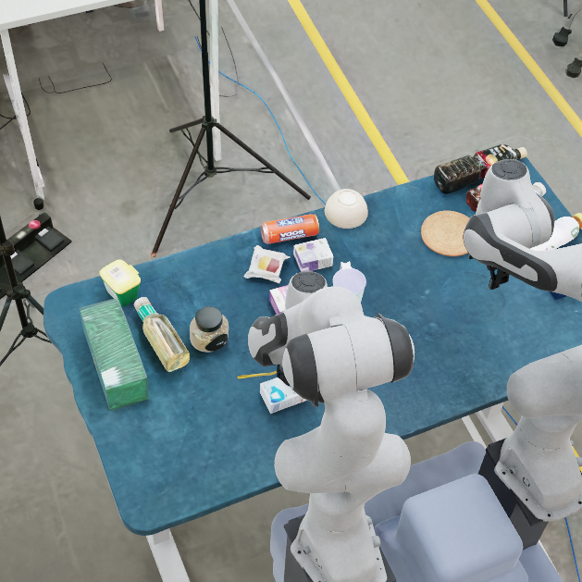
[INFO] distance camera to the white packet at <266, 258> (meters): 2.69
[INFO] deeper object, the orange can at <299, 223> vs the spot at <317, 488>: orange can at <299, 223>
[INFO] the spot at <530, 536> distance from the beige bowl at <342, 214> (meters): 0.94
[INFO] the beige bowl at <342, 214> distance from viewpoint (meters): 2.78
[INFO] camera depth of the large dark bottle at <460, 178> (meters): 2.86
[INFO] sensor-to-spot at <366, 426> distance (meters): 1.73
[INFO] direct distance the large dark bottle at <460, 178>–the orange can at <299, 223> (meters): 0.47
[INFO] the spot at <166, 342> depth (from camera) (meters): 2.49
